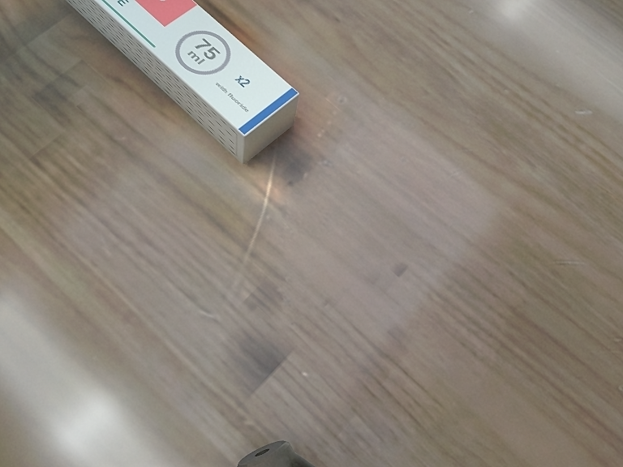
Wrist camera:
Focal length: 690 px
The camera is separated from the toothpaste box at column 206, row 92 by 315 mm.
The distance separating the point at column 152, row 429 and the toothpaste box at column 206, row 92 is roughly 151 mm.
The distance between the lens and the point at column 615, row 453 is 303 mm.
The vector from the point at column 235, row 103 to the point at column 615, row 453 has a length of 231 mm.
